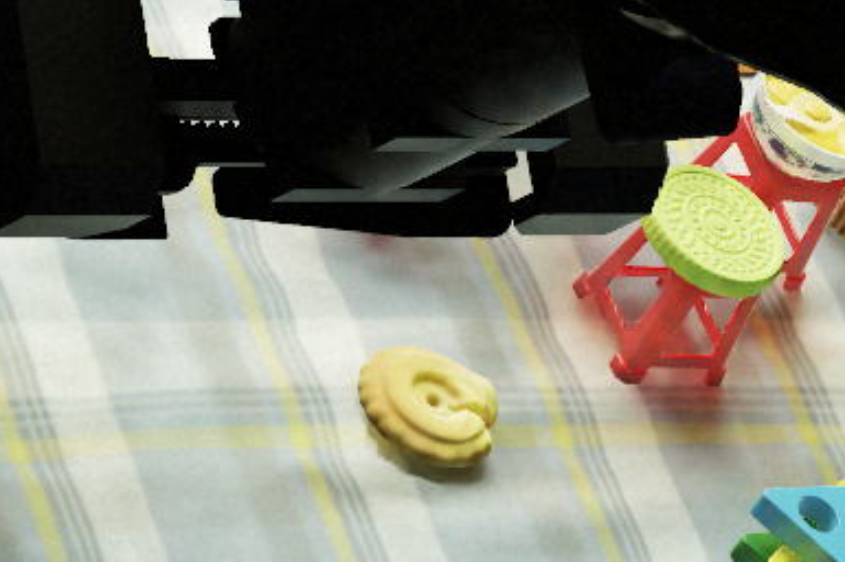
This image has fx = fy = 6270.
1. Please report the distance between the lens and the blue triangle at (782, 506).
1.74 meters
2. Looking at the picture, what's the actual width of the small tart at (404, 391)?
0.04 meters
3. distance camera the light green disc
1.78 meters
